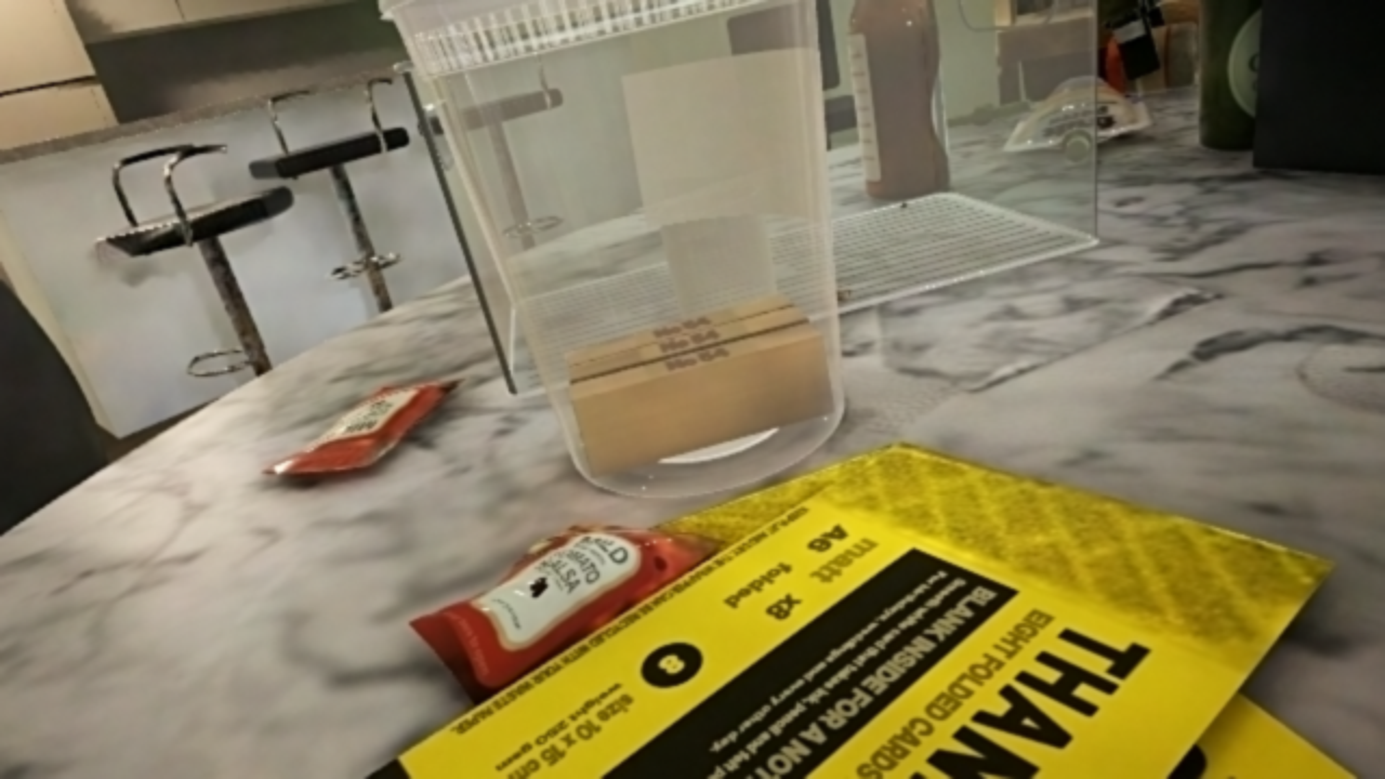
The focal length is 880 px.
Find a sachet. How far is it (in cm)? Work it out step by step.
Position in the image: (555, 602)
Opposite edges: (444, 664), (654, 530)
Span in pixels = sqrt((654 - 444)**2 + (664 - 530)**2) = 249 px
Physical span ~ 5.7 cm
Depth = focal length * physical span / span in pixels = 880 * 5.7 / 249 = 20.1 cm
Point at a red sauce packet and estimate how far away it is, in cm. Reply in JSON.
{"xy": [362, 423], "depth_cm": 32.3}
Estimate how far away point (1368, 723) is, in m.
0.136
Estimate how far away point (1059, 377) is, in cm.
26.2
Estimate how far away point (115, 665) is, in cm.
22.5
